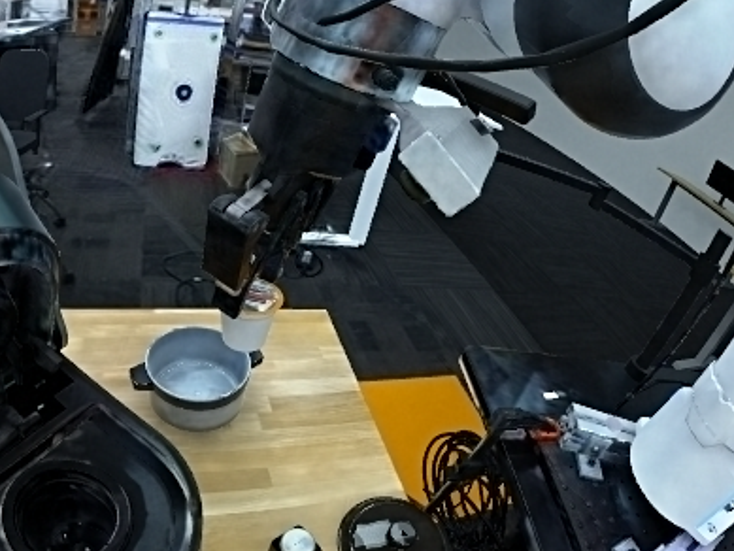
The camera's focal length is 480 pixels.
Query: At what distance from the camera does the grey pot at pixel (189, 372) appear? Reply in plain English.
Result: In this image, the depth of the grey pot at pixel (189, 372) is roughly 577 mm.
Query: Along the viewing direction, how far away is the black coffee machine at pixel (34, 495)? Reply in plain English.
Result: The scene depth at the black coffee machine at pixel (34, 495) is 152 mm.
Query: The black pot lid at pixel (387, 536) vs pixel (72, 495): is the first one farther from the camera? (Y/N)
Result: Y
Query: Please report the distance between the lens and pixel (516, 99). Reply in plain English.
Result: From the viewpoint of this photo, pixel (516, 99) is 573 mm away.
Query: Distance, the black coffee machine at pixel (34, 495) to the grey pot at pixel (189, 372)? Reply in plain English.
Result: Measured in 3D, the distance from the black coffee machine at pixel (34, 495) to the grey pot at pixel (189, 372) is 435 mm.
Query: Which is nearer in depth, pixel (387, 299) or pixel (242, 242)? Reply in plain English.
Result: From the camera's viewpoint, the closer of pixel (387, 299) and pixel (242, 242) is pixel (242, 242).
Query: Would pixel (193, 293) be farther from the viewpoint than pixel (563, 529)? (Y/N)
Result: Y
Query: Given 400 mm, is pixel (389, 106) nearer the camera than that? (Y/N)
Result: Y
